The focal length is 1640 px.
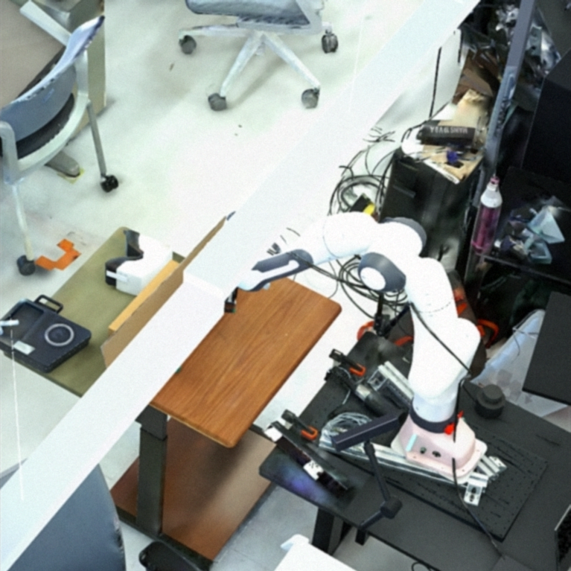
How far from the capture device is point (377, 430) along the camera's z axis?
4064mm

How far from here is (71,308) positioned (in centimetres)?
481.4

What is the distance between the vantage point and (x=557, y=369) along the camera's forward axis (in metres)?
4.76

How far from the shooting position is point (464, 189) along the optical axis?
5.87m

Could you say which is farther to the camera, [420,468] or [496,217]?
[496,217]

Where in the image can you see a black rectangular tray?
(48, 341)

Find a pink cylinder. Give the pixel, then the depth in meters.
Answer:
[486, 237], 5.277 meters

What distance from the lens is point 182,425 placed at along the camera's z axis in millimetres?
5255

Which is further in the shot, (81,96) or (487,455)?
(81,96)

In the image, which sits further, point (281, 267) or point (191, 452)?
point (191, 452)

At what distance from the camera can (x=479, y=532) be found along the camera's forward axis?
4.29m

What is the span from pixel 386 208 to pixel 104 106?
126.8cm

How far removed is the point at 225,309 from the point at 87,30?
54.68 inches

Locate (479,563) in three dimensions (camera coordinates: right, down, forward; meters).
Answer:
(0.499, 0.713, 4.224)

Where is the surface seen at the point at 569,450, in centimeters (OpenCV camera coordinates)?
(77.7, 45.0, 449.4)

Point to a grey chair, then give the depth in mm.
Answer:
(25, 144), 5462 mm

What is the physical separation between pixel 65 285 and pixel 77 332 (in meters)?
0.23

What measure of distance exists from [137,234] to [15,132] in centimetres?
72.5

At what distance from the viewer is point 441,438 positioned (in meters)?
4.29

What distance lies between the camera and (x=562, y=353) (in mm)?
4805
